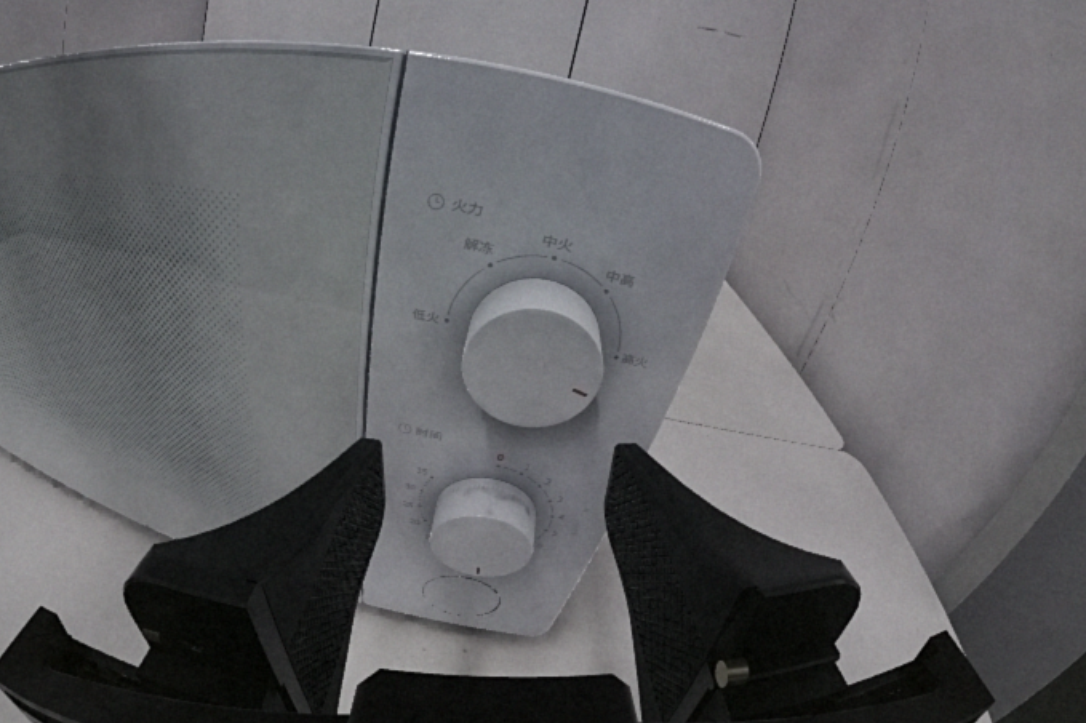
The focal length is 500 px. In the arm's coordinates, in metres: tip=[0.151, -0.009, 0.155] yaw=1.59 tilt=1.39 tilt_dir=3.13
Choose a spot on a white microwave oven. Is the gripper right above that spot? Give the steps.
White microwave oven: pixel (215, 367)
Going straight down, the gripper lands at: (434, 687)
Gap right in the picture ≈ -0.100 m
Gap up in the picture ≈ 0.039 m
Picture right, in the arm's axes = (cos(yaw), sin(yaw)) = (cos(1.59), sin(1.59)) = (-0.019, 1.000)
Picture up, in the arm's axes = (-sin(yaw), cos(yaw)) = (-1.000, -0.019)
Move = gap right × picture right + gap up × picture up = -0.100 × (-0.019, 1.000) + 0.039 × (-1.000, -0.019) = (-0.037, -0.101) m
Target = tip + move = (0.151, -0.009) + (-0.037, -0.101) = (0.114, -0.110) m
Length of the move = √((-0.037)² + (-0.101)²) = 0.108 m
Lined up (within 0.02 m)? 0.108 ≥ 0.02, so no
